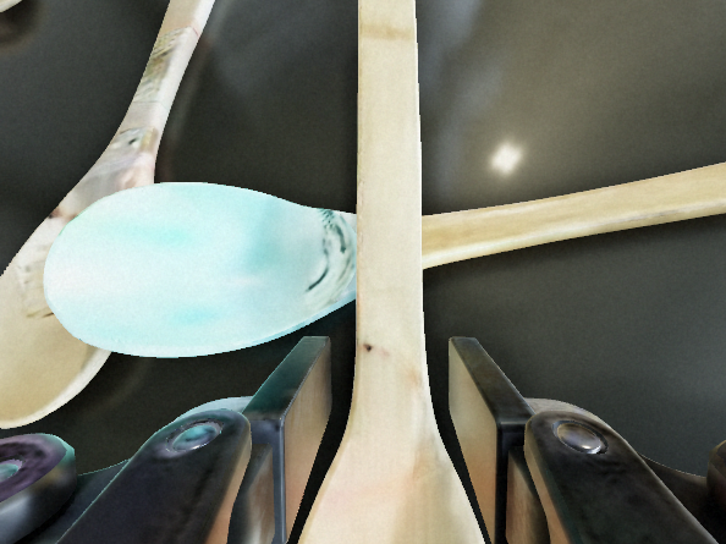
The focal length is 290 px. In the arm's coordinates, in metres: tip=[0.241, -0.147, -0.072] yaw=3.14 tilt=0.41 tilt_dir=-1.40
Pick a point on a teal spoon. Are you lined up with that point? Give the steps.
Teal spoon: pixel (256, 270)
Going straight down, the gripper lands at: (390, 369)
Gap right in the picture ≈ -0.052 m
Gap up in the picture ≈ 0.034 m
Picture right, in the arm's axes = (cos(yaw), sin(yaw)) = (cos(3.14), sin(3.14)) = (-1.000, 0.002)
Picture up, in the arm's axes = (-sin(yaw), cos(yaw)) = (-0.002, -1.000)
Move = gap right × picture right + gap up × picture up = -0.052 × (-1.000, 0.002) + 0.034 × (-0.002, -1.000) = (0.052, -0.034) m
Target = tip + move = (0.241, -0.147) + (0.052, -0.034) = (0.293, -0.181) m
Length of the move = √(0.052² + (-0.034)²) = 0.062 m
Lined up (within 0.02 m)? 0.062 ≥ 0.02, so no
